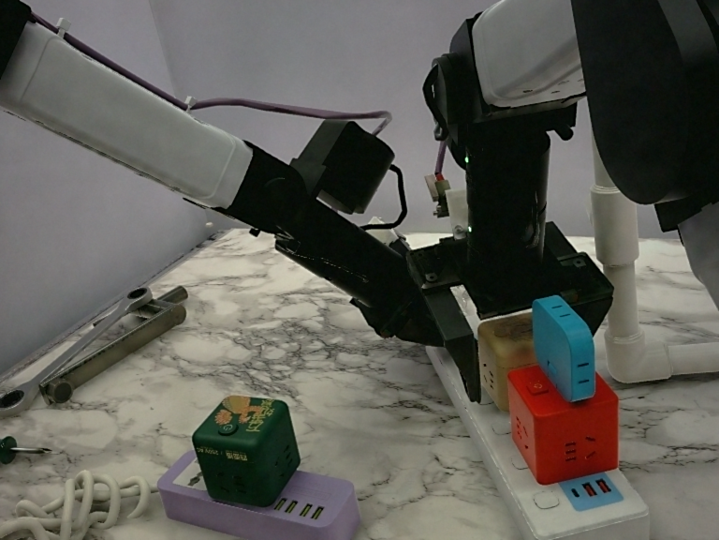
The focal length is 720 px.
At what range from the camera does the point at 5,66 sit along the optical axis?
415 millimetres

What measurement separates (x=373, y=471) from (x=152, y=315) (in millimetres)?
423

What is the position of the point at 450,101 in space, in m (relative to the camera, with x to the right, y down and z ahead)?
(0.057, -0.105, 0.452)

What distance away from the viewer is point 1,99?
431mm

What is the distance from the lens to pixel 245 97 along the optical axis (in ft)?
3.62

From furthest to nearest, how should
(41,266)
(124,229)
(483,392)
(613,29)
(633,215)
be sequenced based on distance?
1. (124,229)
2. (41,266)
3. (483,392)
4. (633,215)
5. (613,29)

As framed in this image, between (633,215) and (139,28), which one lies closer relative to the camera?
(633,215)

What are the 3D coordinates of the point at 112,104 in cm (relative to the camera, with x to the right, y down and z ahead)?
(-16.3, -10.9, 47.8)

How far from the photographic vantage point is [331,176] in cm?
61.7

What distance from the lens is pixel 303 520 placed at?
1.663 ft

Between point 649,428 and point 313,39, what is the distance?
688mm

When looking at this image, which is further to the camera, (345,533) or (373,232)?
(373,232)

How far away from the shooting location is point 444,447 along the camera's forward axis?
23.75 inches

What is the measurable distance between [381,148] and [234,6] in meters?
0.54

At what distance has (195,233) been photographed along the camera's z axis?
121.6cm

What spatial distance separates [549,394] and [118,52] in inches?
33.02

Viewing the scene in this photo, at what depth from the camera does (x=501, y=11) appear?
1.265 feet
